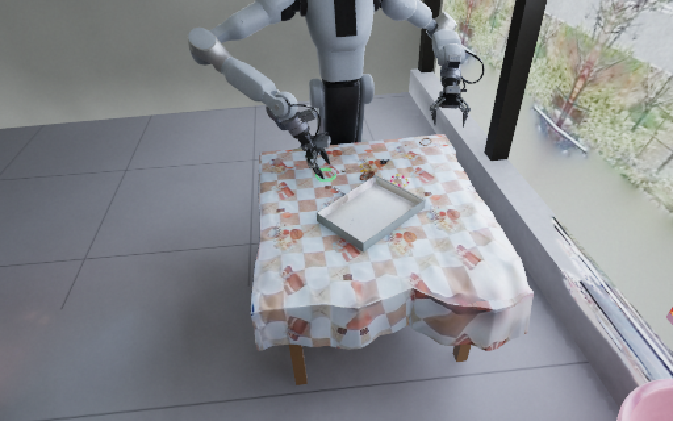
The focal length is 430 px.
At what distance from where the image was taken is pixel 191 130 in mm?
3079

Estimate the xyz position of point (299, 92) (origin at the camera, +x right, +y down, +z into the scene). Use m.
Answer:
(-0.295, -0.926, 3.356)

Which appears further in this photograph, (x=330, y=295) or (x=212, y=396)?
(x=212, y=396)

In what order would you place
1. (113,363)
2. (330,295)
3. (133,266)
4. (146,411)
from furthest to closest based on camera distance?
(133,266)
(113,363)
(146,411)
(330,295)

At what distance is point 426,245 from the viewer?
131.4 centimetres

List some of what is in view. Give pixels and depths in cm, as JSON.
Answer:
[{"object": "grey green tray", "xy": [368, 211], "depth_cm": 144.6}]

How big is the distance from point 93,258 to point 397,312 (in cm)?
159.9

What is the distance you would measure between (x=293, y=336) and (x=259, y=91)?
0.801 m

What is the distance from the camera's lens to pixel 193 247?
210.4 cm

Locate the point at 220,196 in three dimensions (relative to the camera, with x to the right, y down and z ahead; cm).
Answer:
(-66.4, -7.9, 243.3)

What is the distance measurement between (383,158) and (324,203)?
0.365 m

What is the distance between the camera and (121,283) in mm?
1935

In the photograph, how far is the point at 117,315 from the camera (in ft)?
5.890

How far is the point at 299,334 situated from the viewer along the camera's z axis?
1211mm

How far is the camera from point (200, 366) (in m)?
1.593

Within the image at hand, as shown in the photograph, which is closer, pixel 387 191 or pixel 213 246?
pixel 387 191

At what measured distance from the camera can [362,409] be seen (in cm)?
144.3

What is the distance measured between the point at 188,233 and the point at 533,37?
1881 millimetres
